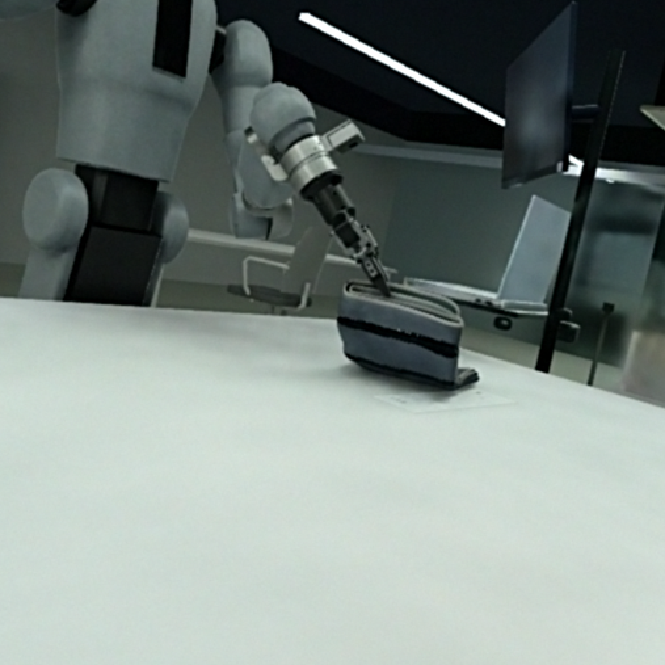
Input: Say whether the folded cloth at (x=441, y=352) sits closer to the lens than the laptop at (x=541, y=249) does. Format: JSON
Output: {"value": true}
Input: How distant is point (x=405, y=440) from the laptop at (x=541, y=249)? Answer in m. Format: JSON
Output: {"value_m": 1.083}
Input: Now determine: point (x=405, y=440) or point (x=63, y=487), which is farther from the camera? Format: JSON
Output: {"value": "point (x=405, y=440)"}
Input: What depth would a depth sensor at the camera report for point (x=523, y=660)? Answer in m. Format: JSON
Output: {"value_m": 0.400}
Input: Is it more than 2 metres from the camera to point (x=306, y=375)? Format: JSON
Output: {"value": false}
